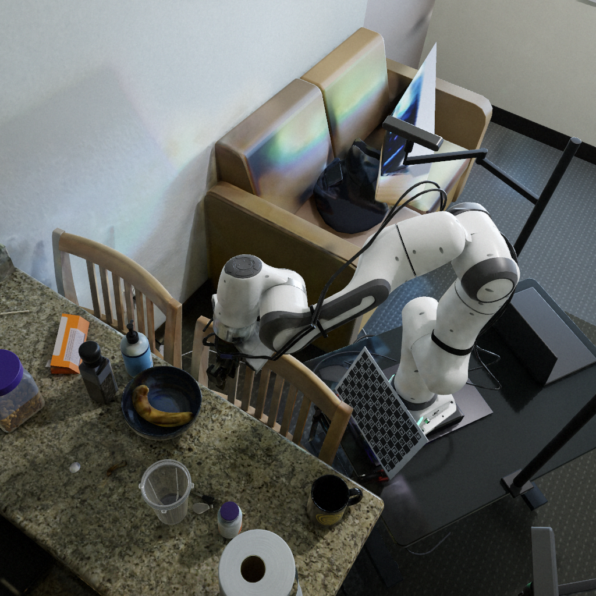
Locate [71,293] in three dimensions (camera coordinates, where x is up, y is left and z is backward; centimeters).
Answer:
(1.6, 70.9, -189.4)

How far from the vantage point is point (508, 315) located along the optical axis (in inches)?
72.70

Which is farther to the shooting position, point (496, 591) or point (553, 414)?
point (496, 591)

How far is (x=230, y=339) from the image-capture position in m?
1.222

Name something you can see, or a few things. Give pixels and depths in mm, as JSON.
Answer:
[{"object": "clear plastic container", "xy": [173, 489], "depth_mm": 1324}, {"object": "black pepper mill", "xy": [100, 379], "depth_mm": 1387}, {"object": "ripe banana", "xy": [169, 418], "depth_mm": 1417}, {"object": "wooden chair", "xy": [67, 287], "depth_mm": 1860}]

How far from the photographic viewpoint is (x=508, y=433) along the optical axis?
176.2 centimetres

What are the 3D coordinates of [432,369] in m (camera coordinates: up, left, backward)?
(-0.161, -0.303, -1.360)

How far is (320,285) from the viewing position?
237.3 centimetres

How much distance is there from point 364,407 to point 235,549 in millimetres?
718

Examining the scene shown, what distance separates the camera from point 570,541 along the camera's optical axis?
7.654 feet

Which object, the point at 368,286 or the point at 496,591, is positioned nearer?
the point at 368,286

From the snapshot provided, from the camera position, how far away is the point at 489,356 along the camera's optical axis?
1924mm

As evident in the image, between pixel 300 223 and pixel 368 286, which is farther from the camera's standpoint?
pixel 300 223

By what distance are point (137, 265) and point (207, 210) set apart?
0.842 meters

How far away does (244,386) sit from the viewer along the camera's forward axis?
1.677 meters

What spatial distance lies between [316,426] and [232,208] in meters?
0.953

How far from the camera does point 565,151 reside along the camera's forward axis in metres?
1.588

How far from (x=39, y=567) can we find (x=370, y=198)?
1905 millimetres
